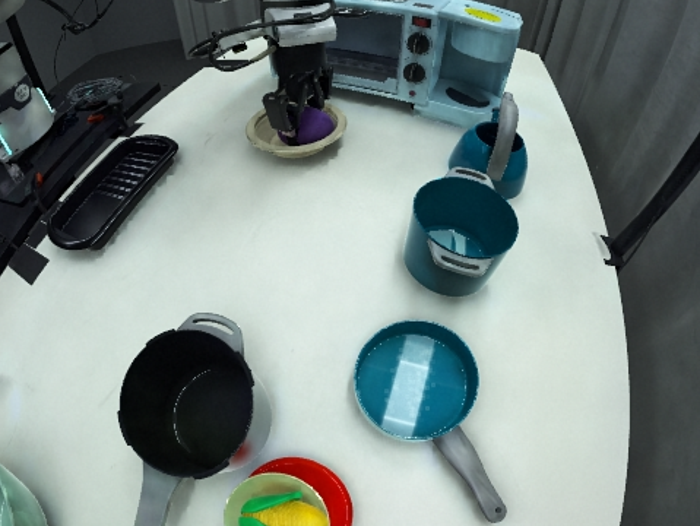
I'm wondering how far the teal frying pan near column 437, row 392 is from the teal pot near column 472, row 218. ~21.0 centimeters
I'm wondering how far the purple eggplant near column 310, row 116 is from the black baking tray near column 117, row 183. ~33.9 centimeters
I'm wondering how far point column 608, row 9 is from the black saucepan near column 193, row 396. ~150.7 centimeters
I'm wondering how far point column 183, row 199 is from point column 351, row 161. ~25.4 centimeters
I'm wondering how far point column 459, row 383 is from point column 179, row 512. ~29.4 centimeters
